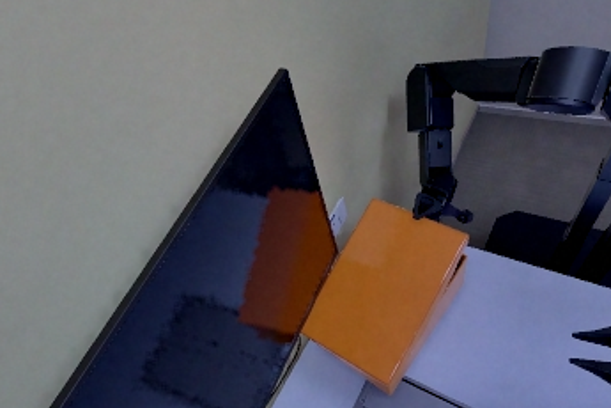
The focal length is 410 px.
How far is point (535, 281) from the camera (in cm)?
112.1
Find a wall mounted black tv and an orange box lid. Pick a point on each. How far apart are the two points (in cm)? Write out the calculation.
Wall mounted black tv: pixel (216, 311), depth ≈ 59.2 cm
Orange box lid: pixel (381, 275), depth ≈ 98.1 cm
Gap across the image ≈ 33.6 cm
Depth gap = 98.1 − 59.2 = 38.9 cm
Straight-line distance = √(gap across the image² + depth gap²) = √(33.6² + 38.9²) = 51.4 cm
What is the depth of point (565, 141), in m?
2.17
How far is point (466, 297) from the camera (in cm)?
115.1
